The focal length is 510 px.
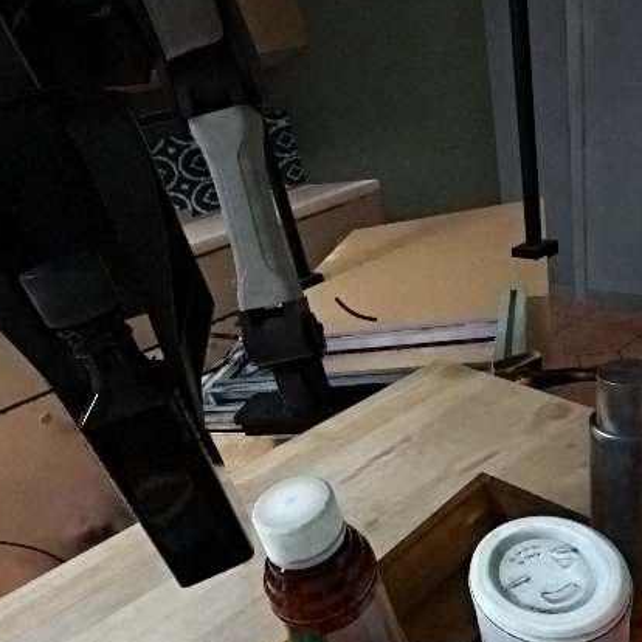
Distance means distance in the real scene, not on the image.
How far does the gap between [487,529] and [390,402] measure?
0.225 metres

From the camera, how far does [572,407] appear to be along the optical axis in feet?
1.369

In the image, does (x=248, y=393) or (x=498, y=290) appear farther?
(x=498, y=290)

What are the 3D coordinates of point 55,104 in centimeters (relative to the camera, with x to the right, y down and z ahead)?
(-8.9, -7.0, 20.0)

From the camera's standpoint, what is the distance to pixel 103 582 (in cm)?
37.8

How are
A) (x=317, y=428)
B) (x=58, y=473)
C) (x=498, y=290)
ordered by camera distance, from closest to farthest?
(x=317, y=428) < (x=498, y=290) < (x=58, y=473)

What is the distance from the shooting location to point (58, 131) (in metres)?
0.202

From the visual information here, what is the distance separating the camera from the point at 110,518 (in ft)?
5.574

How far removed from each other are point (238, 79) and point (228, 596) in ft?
1.533

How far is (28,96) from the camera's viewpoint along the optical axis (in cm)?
20.5

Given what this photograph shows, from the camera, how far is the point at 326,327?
3.336 feet

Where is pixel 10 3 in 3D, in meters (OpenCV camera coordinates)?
(-0.124, -0.125, 0.247)

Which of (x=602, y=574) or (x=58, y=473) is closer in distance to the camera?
(x=602, y=574)

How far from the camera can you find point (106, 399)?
0.200m

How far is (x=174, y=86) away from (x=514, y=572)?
1.792ft

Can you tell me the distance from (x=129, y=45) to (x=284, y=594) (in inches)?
11.49

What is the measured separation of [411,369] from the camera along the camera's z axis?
69.6 centimetres
